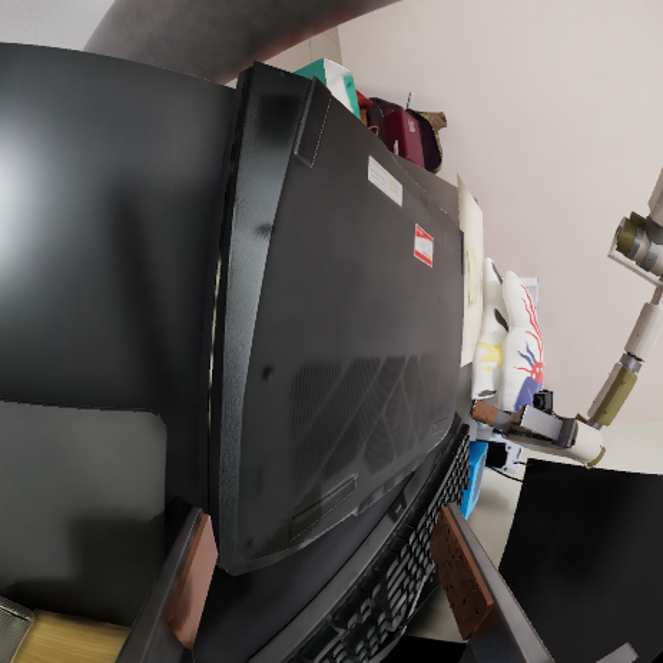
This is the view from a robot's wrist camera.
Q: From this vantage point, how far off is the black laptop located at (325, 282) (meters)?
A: 0.160 meters.
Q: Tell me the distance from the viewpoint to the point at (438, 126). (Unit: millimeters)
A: I'd estimate 1203 millimeters.
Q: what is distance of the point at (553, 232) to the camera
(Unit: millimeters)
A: I'd say 1185 millimeters.
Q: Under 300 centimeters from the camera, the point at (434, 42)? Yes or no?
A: yes
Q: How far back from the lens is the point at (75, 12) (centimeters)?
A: Roughly 25.6 centimeters.
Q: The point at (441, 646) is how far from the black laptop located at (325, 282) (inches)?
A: 23.0 inches
